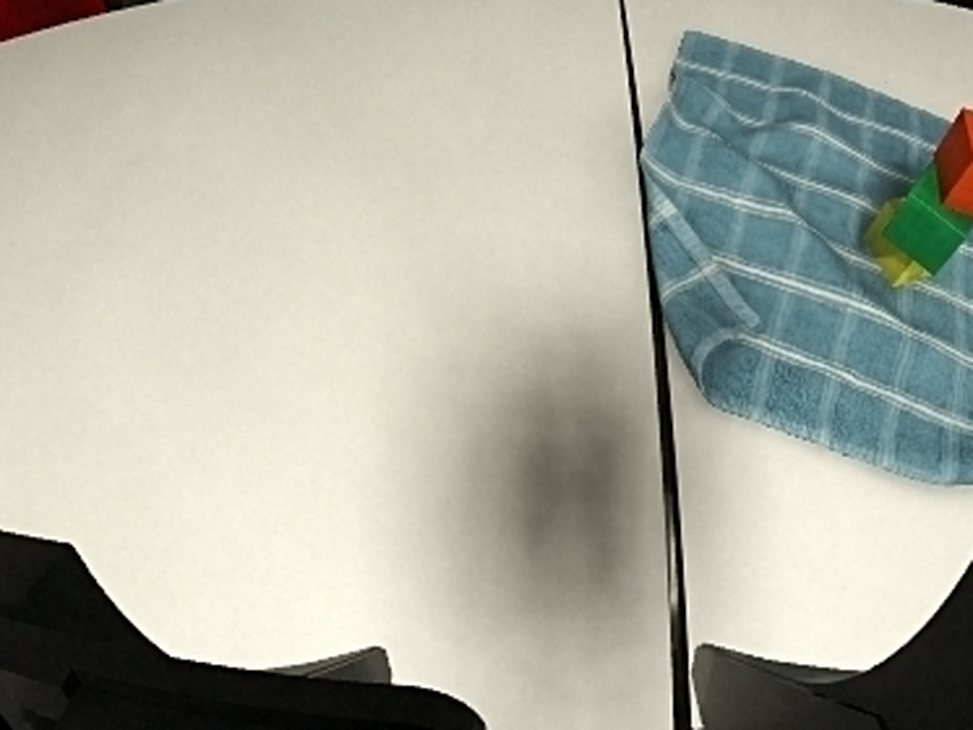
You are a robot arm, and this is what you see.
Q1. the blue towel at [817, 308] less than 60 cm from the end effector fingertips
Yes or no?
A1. Yes.

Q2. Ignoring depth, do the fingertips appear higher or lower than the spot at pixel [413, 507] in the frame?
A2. Lower.

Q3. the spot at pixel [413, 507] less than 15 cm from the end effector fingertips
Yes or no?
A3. No.

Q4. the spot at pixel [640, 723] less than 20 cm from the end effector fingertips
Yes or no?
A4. No.

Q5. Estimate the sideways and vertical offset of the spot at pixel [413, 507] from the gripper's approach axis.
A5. Left: 8.3 cm, then down: 12.4 cm.

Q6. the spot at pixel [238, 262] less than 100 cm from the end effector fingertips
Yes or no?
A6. Yes.

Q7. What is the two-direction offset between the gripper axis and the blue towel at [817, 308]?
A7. Right: 20.1 cm, then down: 3.3 cm.

